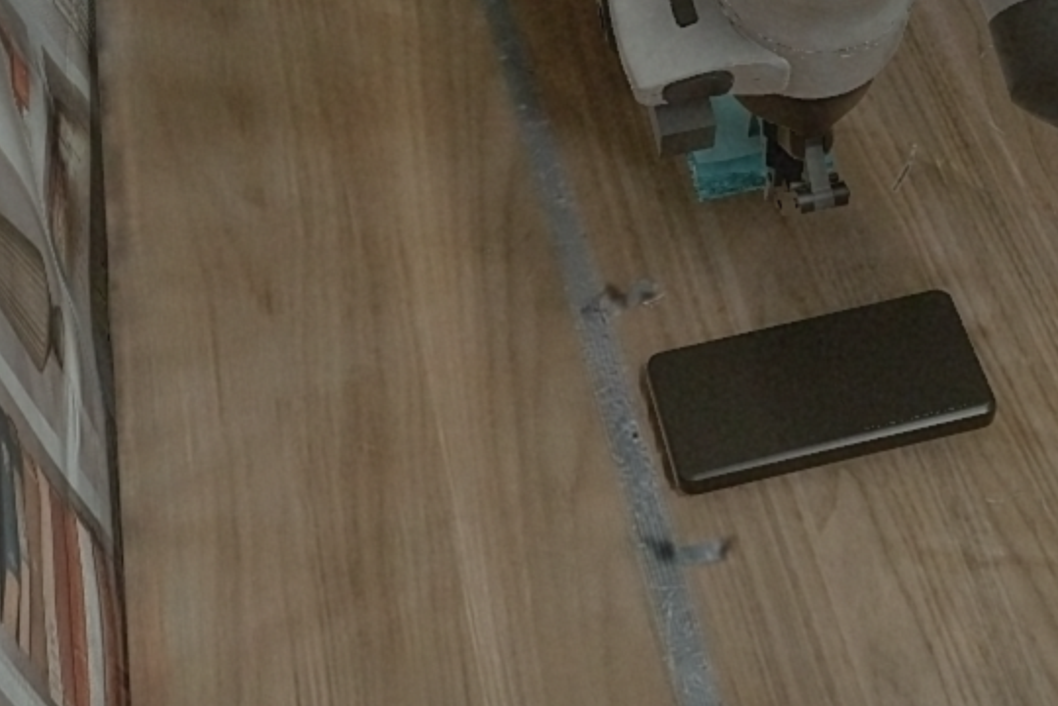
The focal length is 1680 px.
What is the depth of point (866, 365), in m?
0.874
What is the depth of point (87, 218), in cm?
107.4
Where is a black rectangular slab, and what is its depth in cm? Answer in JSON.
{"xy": [855, 399], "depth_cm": 86.3}
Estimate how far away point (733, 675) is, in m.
0.799
